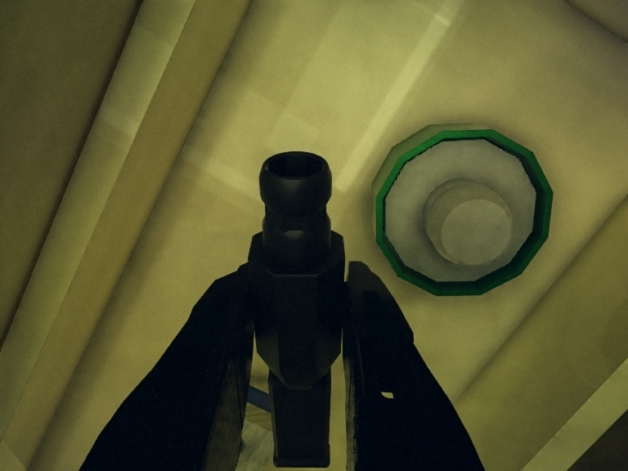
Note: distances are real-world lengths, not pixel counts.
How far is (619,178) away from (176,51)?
17.9 centimetres

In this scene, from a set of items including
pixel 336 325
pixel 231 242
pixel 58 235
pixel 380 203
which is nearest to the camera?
pixel 336 325

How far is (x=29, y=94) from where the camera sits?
106 mm

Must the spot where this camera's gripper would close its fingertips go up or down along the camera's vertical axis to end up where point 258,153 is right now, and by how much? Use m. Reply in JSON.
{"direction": "up", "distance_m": 0.043}

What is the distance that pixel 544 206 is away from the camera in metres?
0.17

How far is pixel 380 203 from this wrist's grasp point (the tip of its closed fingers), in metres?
0.07

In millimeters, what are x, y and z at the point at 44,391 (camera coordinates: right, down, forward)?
(-117, 68, 203)

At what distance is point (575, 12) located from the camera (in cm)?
17.6

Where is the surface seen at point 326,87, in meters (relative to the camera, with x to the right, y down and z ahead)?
(0.005, -0.060, 0.190)

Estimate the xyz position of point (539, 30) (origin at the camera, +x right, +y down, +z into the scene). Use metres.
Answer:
(0.086, -0.078, 0.179)

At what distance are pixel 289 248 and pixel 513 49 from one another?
14.3cm

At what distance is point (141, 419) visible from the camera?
7.0cm

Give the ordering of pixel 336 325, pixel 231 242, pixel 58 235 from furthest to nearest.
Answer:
pixel 231 242, pixel 58 235, pixel 336 325

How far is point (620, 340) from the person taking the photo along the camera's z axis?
0.16 metres

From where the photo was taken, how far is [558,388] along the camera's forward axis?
175 millimetres

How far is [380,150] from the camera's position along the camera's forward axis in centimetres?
19.6

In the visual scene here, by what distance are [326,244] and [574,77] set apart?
14.8 centimetres

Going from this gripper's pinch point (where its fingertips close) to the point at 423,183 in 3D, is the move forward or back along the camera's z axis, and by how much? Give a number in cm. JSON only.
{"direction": "forward", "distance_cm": 6.1}

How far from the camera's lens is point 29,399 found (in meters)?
0.19

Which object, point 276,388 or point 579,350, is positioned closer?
point 276,388

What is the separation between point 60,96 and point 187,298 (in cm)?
12.3

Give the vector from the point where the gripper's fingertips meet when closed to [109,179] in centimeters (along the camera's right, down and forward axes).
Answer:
(-6.0, -2.6, 3.2)

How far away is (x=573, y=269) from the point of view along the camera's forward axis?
0.20 meters

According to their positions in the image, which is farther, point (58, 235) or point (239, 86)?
point (239, 86)

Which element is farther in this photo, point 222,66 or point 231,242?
point 231,242

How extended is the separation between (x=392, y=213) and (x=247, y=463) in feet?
0.43

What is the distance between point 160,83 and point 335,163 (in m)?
0.08
